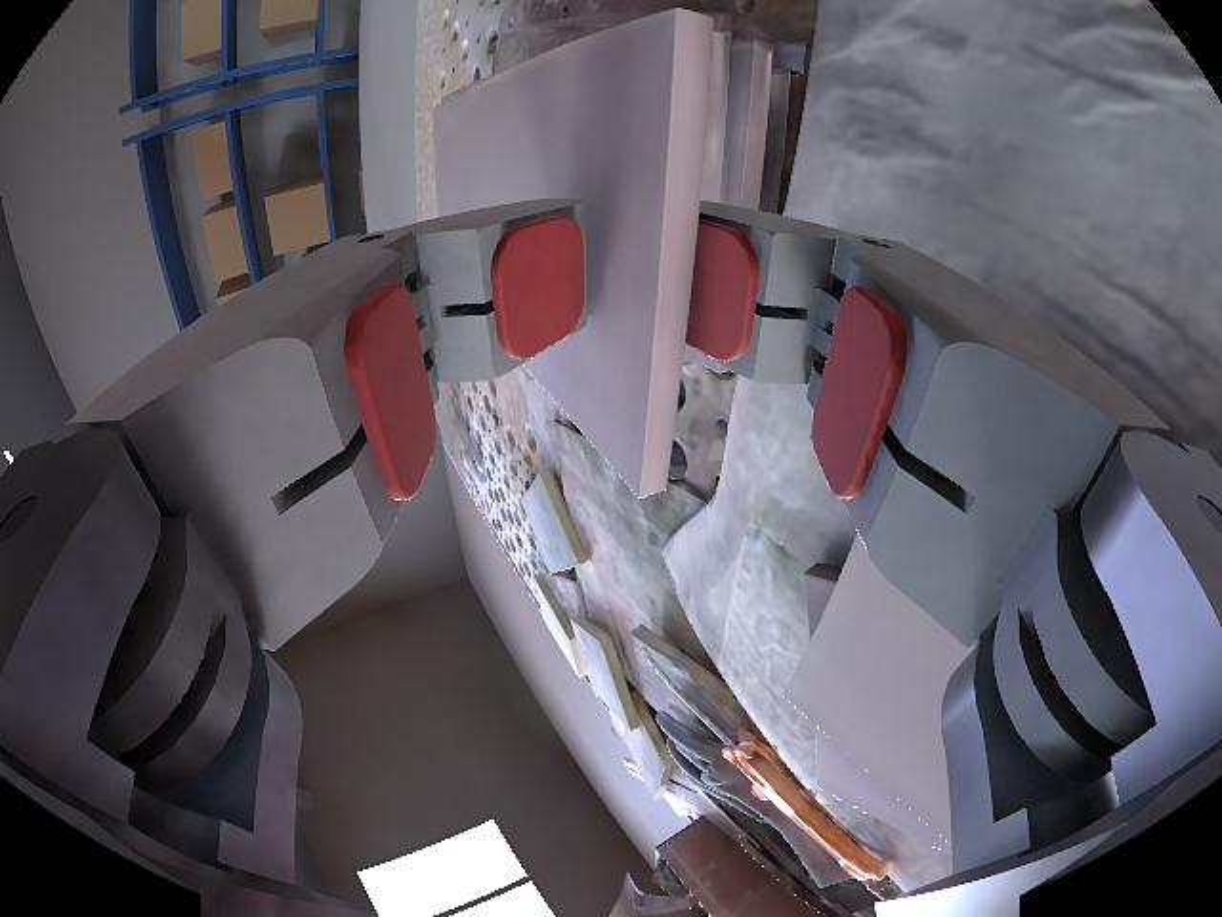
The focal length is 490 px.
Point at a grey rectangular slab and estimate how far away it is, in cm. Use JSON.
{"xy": [541, 501], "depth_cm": 50.8}
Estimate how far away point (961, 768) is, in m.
0.04
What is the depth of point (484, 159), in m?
0.18
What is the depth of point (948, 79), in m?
0.07
